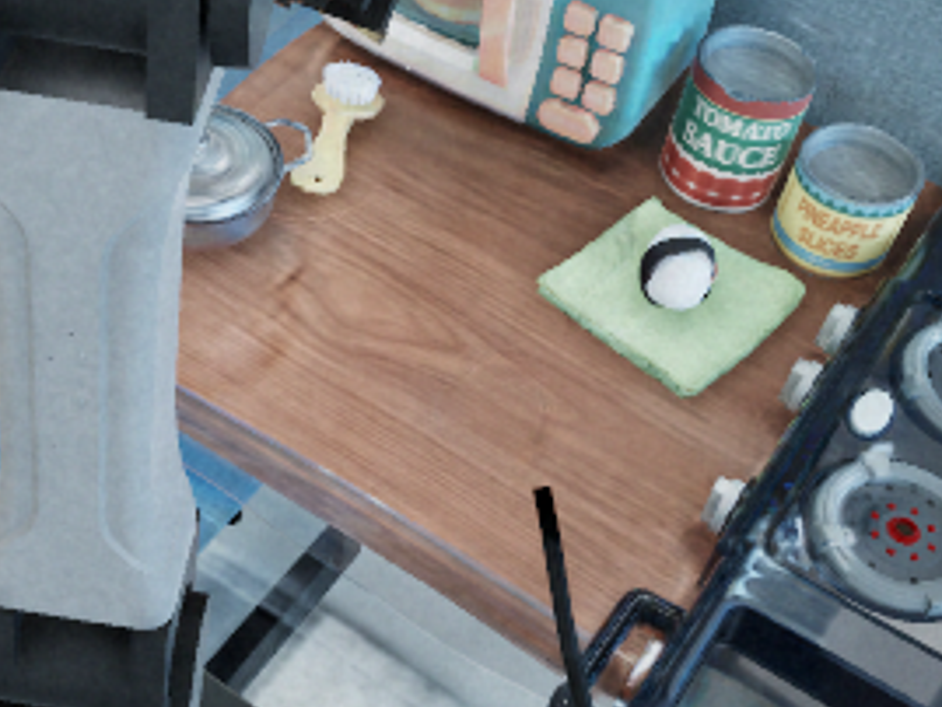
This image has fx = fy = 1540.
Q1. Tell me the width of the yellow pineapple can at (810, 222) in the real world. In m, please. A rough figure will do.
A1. 0.06 meters

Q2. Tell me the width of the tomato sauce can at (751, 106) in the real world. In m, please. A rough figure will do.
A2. 0.06 meters

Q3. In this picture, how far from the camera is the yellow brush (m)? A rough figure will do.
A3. It's about 0.90 meters away.

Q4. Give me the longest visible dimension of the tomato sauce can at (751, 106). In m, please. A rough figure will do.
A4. Somewhere around 0.10 meters.

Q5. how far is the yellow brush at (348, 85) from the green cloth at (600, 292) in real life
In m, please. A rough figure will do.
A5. That's roughly 0.19 meters.

